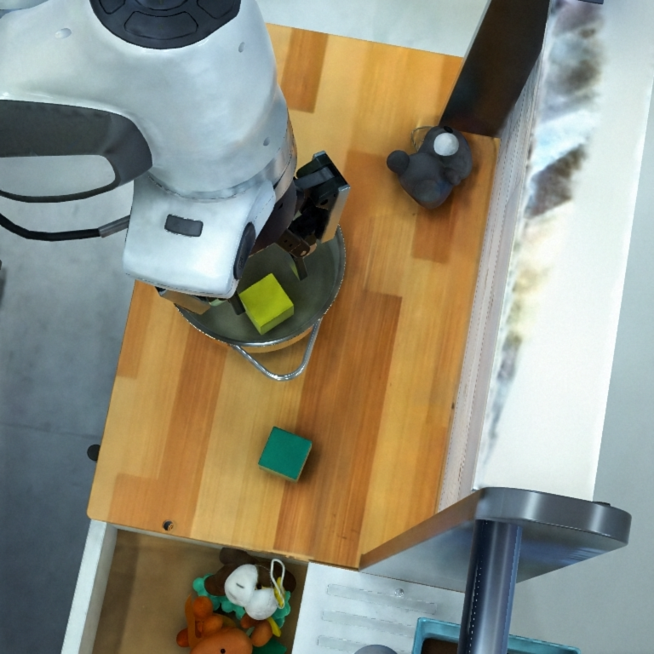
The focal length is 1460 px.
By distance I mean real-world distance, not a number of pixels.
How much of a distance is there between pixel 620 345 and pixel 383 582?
713 millimetres

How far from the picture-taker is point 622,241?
608 mm

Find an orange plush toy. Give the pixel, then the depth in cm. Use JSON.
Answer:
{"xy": [201, 629], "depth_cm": 107.6}

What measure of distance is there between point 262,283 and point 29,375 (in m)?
0.668

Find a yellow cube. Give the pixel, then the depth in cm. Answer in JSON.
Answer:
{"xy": [261, 306], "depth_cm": 104.3}

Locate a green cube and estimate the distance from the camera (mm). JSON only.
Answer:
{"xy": [278, 459], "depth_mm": 1023}

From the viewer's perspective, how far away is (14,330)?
5.423ft

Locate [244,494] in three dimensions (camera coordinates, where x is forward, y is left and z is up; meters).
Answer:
(1.047, 0.059, -0.120)

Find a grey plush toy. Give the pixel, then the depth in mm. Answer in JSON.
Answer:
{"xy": [435, 172], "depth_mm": 1069}

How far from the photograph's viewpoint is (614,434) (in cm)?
164.4

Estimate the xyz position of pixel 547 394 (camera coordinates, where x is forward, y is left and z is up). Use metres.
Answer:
(0.596, -0.090, -0.028)

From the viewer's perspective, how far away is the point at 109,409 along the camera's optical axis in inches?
41.66

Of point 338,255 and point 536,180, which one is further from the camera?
point 338,255

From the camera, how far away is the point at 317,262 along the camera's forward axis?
42.61 inches

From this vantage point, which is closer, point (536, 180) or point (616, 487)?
point (536, 180)

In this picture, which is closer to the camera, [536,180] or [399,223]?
[536,180]

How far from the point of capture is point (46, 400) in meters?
1.637

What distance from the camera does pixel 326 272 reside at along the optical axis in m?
1.078

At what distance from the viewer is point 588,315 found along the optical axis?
1.976 feet

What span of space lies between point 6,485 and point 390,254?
70.3 cm

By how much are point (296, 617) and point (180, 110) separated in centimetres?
53.7
